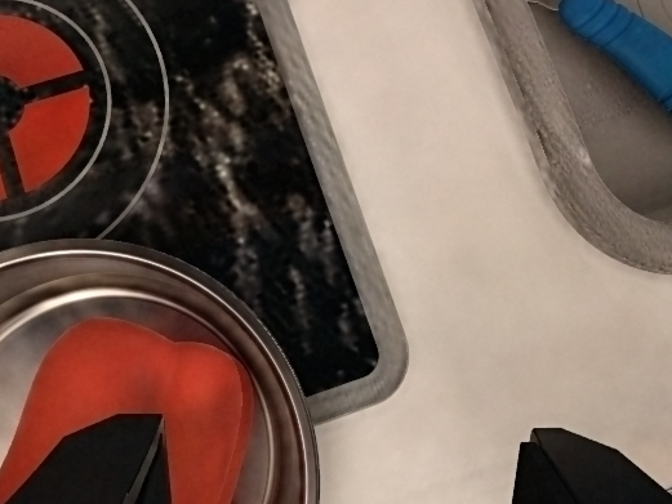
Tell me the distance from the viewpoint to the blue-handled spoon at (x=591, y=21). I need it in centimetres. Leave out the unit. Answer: 24.2
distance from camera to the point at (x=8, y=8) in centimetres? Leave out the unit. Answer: 16.6
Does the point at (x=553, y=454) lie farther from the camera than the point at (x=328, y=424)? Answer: no
